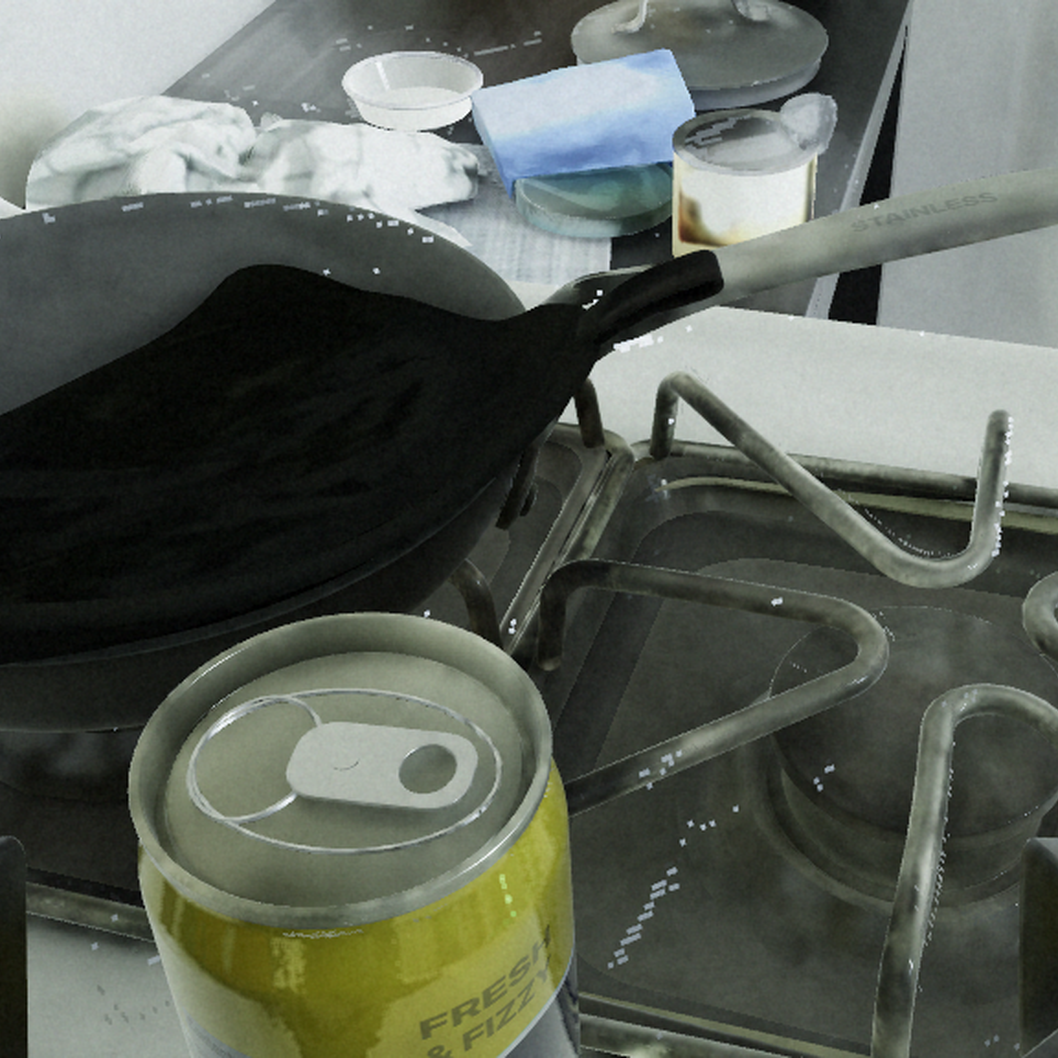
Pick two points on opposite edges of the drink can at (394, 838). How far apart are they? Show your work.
Physical size ≈ 5.3 cm
Opposite edges: (138, 853), (569, 829)
Size in the image = √((569 - 138)² + (853 - 829)²) = 432 px
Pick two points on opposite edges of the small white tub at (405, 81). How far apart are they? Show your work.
Physical size ≈ 8.7 cm
Opposite edges: (345, 90), (473, 90)
Size in the image = 473 - 345 = 128 px
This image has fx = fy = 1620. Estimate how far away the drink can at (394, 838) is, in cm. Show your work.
Depth = focal length · physical size / size in the image = 1620 · 5.3 / 432 = 19.9 cm
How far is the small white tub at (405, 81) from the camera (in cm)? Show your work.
Depth = focal length · physical size / size in the image = 1620 · 8.7 / 128 = 110.1 cm
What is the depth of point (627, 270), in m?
0.41
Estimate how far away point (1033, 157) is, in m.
1.67
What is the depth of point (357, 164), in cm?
93.5
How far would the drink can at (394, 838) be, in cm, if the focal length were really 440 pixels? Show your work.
Depth = focal length · physical size / size in the image = 440 · 5.3 / 432 = 5.4 cm
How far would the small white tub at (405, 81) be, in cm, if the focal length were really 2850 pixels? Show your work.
Depth = focal length · physical size / size in the image = 2850 · 8.7 / 128 = 193.7 cm
